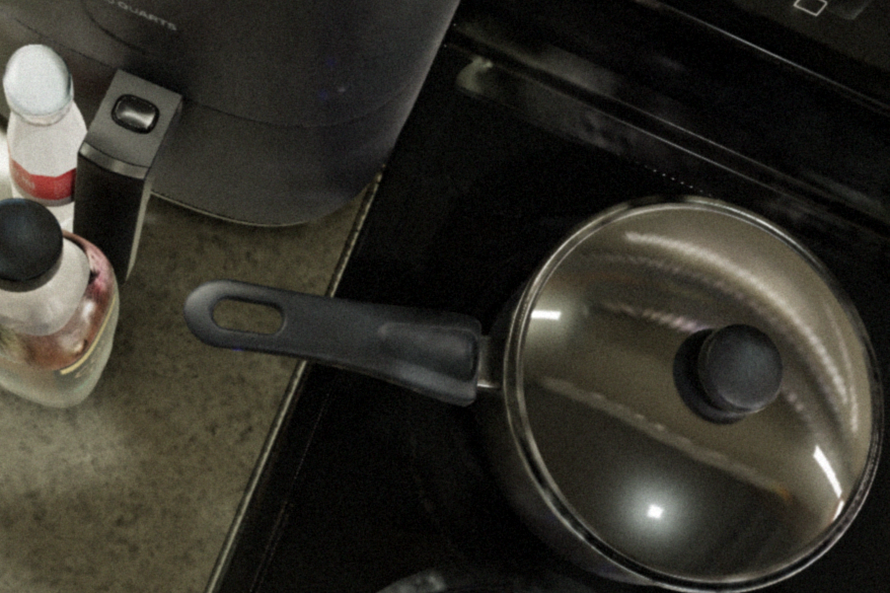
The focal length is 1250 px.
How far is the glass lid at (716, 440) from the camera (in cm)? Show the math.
Physical size ≈ 19.5 cm
Edge pixels: (601, 210), (785, 578)
Apparent size = √((785 − 601)² + (578 − 210)²) = 411 px
Depth = focal length × physical size / apparent size = 1250 × 19.5 / 411 = 59.3 cm
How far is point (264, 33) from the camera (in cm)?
51.4
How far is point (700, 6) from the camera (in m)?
0.625
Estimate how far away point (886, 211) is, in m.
0.744
